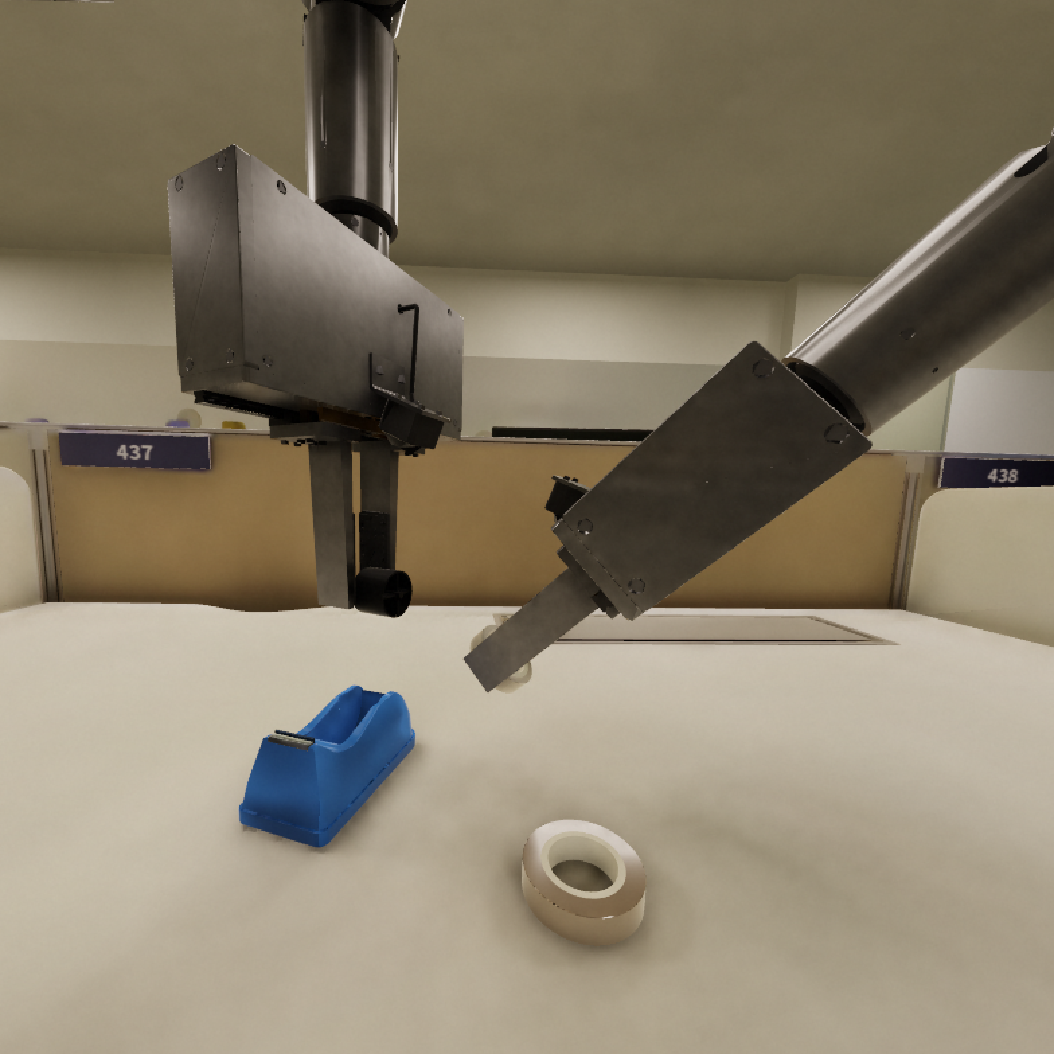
Give me the width of the tan tape roll at pixel (574, 924), please. (in millimetres) Number only.
Answer: 50
What's the distance from my viewpoint to the white desk divider at pixel (1015, 549), in millimetres? Number only.
Answer: 598
In this image, which is closer: the blue tape dispenser or the tan tape roll at pixel (574, 924)?
Answer: tan tape roll
If I drew a straight line from the white desk divider at pixel (1015, 549) to the blue tape dispenser at pixel (300, 795), how long would it be, in millimetres? Number only.
Answer: 906
